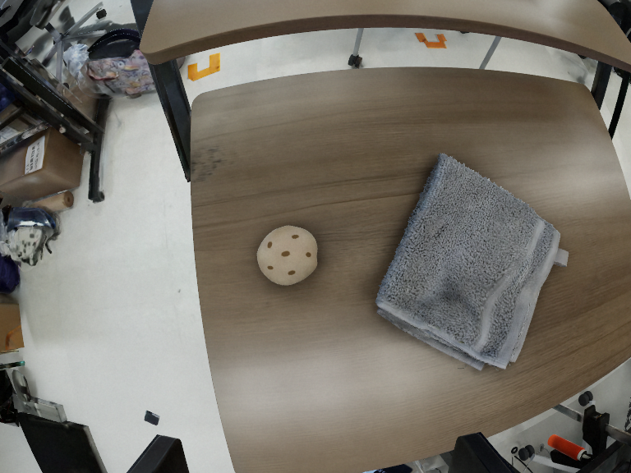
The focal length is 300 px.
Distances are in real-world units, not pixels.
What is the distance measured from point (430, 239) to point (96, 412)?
141.1 centimetres

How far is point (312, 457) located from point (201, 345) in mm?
808

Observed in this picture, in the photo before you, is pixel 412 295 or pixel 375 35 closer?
pixel 412 295

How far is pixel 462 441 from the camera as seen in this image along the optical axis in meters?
0.069

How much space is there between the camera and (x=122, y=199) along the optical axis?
103.6cm

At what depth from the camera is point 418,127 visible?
0.306 metres

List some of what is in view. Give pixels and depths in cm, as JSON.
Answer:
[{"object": "beige toy", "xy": [297, 258], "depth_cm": 25.1}, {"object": "grey towel", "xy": [484, 254], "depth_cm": 25.6}]

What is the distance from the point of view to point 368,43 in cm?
115.1

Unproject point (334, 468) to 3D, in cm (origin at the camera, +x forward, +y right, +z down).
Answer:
(24.7, 2.0, 23.9)

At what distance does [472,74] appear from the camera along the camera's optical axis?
32.0 cm

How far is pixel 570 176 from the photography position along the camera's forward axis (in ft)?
0.970

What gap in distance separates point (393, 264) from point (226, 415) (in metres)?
0.222

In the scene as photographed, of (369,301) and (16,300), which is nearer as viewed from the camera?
(369,301)

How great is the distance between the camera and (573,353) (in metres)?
0.258

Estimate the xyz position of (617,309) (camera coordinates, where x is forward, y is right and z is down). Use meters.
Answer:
(0.263, 0.425, 0.103)

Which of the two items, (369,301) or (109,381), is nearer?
(369,301)

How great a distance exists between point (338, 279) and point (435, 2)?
0.270 meters

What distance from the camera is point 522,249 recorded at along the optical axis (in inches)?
10.27
